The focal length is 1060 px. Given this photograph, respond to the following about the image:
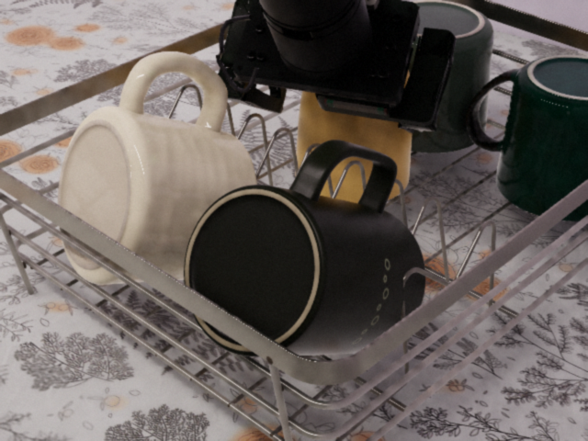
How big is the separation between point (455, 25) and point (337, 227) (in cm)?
31.5

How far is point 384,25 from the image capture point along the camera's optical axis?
0.631m

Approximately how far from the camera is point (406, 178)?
2.438ft

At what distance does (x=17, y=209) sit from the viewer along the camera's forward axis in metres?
0.627

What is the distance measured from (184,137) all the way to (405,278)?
150mm

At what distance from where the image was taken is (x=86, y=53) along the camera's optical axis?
3.249 ft

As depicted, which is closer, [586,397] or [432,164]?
[586,397]

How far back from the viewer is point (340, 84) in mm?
622

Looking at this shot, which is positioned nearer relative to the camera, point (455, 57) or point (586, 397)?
point (586, 397)

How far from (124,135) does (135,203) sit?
4.0 centimetres

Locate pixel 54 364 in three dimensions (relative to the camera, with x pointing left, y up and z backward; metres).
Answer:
(0.144, -0.086, -0.638)

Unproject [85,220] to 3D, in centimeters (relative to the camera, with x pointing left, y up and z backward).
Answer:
(12.0, 0.0, -61.2)

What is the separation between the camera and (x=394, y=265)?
1.801 feet

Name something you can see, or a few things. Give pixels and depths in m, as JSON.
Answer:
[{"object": "metal wire dish rack", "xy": [372, 353], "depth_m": 0.486}]

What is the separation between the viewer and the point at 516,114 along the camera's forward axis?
2.324ft

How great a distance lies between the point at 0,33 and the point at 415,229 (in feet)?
1.887

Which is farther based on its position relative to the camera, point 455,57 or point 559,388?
point 455,57

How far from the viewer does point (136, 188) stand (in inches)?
22.40
